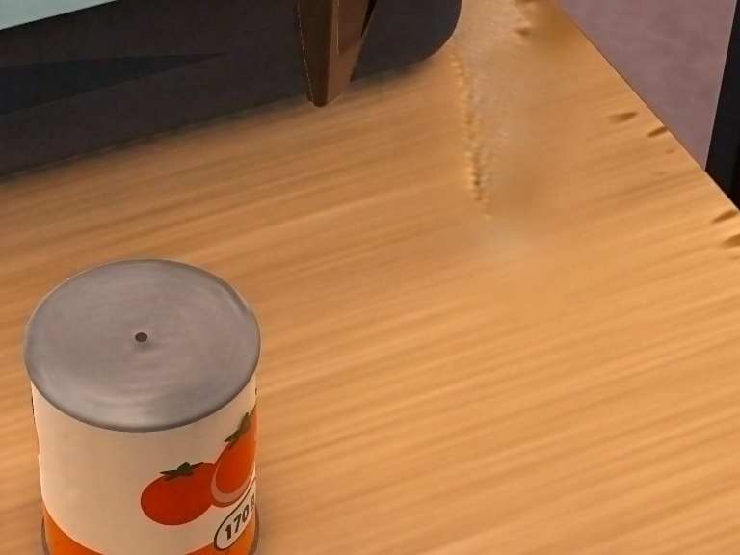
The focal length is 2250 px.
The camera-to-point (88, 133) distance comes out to 55.0cm.
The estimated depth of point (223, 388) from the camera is 42.9cm.
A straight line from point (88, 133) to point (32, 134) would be 1.5cm long.
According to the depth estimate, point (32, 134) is 54.2cm from the camera.
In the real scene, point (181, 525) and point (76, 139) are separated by 13.7cm, point to point.
